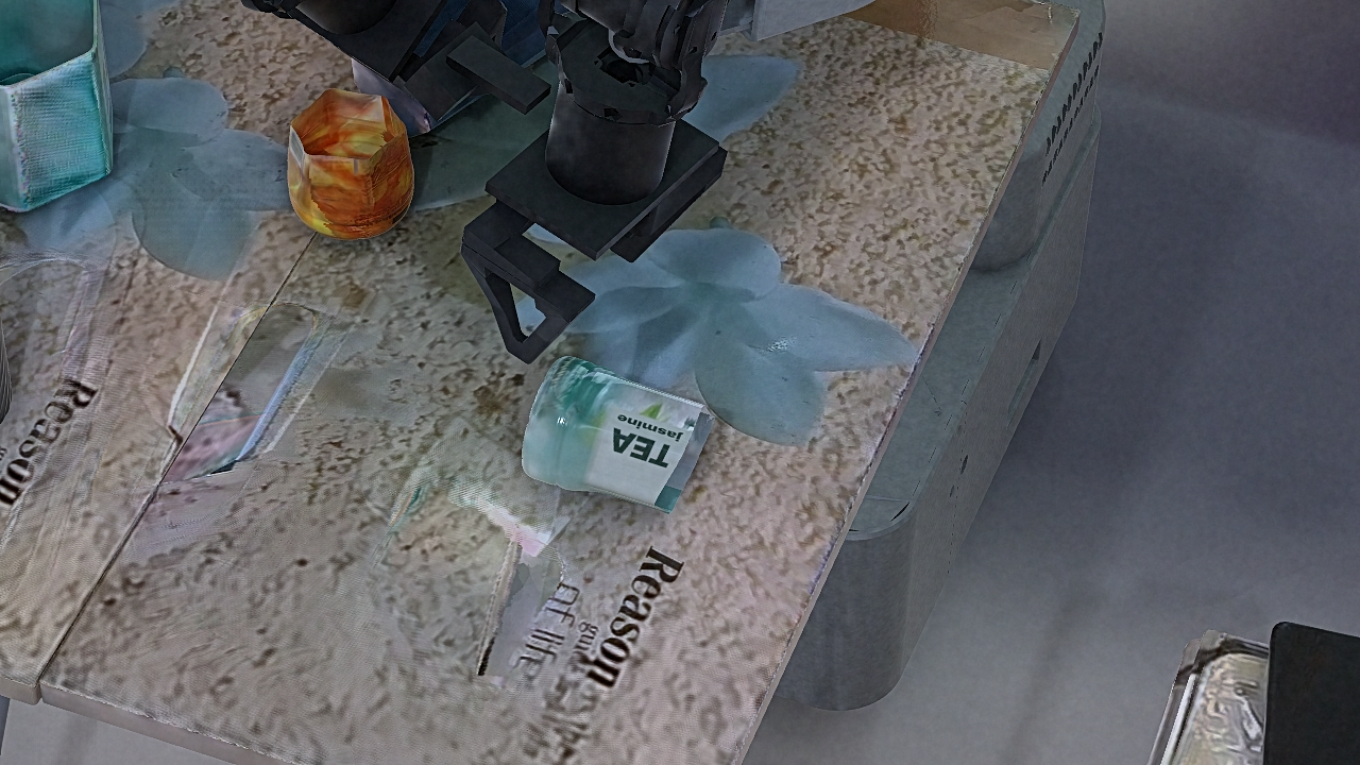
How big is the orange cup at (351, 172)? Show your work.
Real span: about 8.1 cm
Endpoints: (351, 91), (351, 239)
Span in pixels = 239 - 91 = 148 px
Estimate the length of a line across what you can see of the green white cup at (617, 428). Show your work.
Real span: about 5.9 cm
Endpoints: (595, 491), (634, 382)
Span in pixels = sqrt((634 - 595)^2 + (491 - 382)^2) = 116 px
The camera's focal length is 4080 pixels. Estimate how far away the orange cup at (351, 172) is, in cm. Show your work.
Distance = focal length * real span / span in pixels = 4080 * 8.1 / 148 = 223.3 cm
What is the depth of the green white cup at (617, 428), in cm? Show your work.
Distance = focal length * real span / span in pixels = 4080 * 5.9 / 116 = 207.5 cm
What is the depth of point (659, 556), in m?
2.059
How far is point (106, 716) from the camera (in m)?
1.994
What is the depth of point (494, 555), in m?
2.057
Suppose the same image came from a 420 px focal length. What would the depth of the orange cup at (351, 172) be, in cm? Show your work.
Distance = focal length * real span / span in pixels = 420 * 8.1 / 148 = 23.0 cm
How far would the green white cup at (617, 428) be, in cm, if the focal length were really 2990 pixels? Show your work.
Distance = focal length * real span / span in pixels = 2990 * 5.9 / 116 = 152.1 cm
